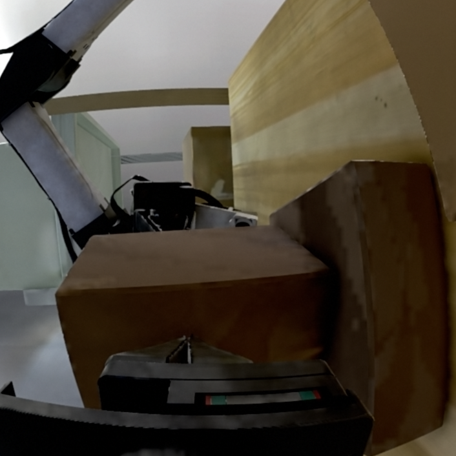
- In the gripper's frame, what's the up/down move from the current aim to the spot at 5,126? I need it in centimetres. Count down as positive.
= -16.6
- How far do I shift left or right to line up with the spot at 5,126? I need it in centimetres. Count right as positive.
= -24.2
- How much do the fingers need to go left or right to get in line with the spot at 159,342? I need it in centimetres. Positive means right.
= -1.6
- remaining end effector advance to the spot at 5,126? I need it in centimetres.
= 22.7
